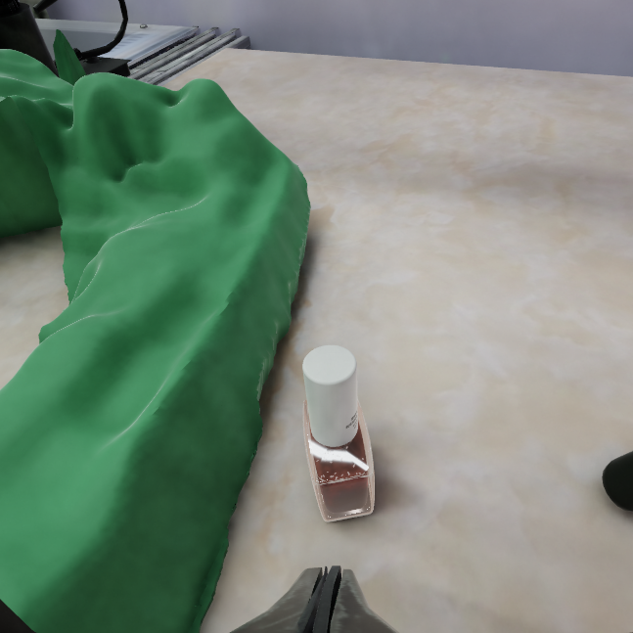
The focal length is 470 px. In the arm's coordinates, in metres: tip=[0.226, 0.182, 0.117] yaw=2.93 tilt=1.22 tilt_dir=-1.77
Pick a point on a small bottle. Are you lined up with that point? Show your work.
Small bottle: pixel (347, 489)
Spot straight below the gripper: (341, 621)
Gap right in the picture ≈ 0.002 m
Gap up in the picture ≈ 0.031 m
Picture right, in the arm's axes = (cos(yaw), sin(yaw)) = (cos(2.93), sin(2.93)) = (-0.978, 0.210)
Picture up, in the arm's axes = (-sin(yaw), cos(yaw)) = (-0.210, -0.978)
Move = gap right · picture right + gap up · picture up = 0.002 · (-0.978, 0.210) + 0.031 · (-0.210, -0.978) = (-0.008, -0.030) m
New position = tip + move = (0.226, 0.182) + (-0.008, -0.030) = (0.218, 0.152) m
Distance to move = √((-0.008)² + (-0.030)²) = 0.031 m
Lined up (within 0.02 m)? 0.031 ≥ 0.02, so no
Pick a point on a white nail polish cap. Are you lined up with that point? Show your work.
White nail polish cap: pixel (333, 400)
Spot straight below the gripper: (341, 621)
Gap right in the picture ≈ -0.001 m
Gap up in the picture ≈ 0.042 m
Picture right, in the arm's axes = (cos(yaw), sin(yaw)) = (cos(2.93), sin(2.93)) = (-0.978, 0.210)
Picture up, in the arm's axes = (-sin(yaw), cos(yaw)) = (-0.210, -0.978)
Move = gap right · picture right + gap up · picture up = -0.001 · (-0.978, 0.210) + 0.042 · (-0.210, -0.978) = (-0.008, -0.041) m
New position = tip + move = (0.226, 0.182) + (-0.008, -0.041) = (0.218, 0.141) m
Distance to move = √((-0.008)² + (-0.041)²) = 0.042 m
Lined up (within 0.02 m)? 0.042 ≥ 0.02, so no
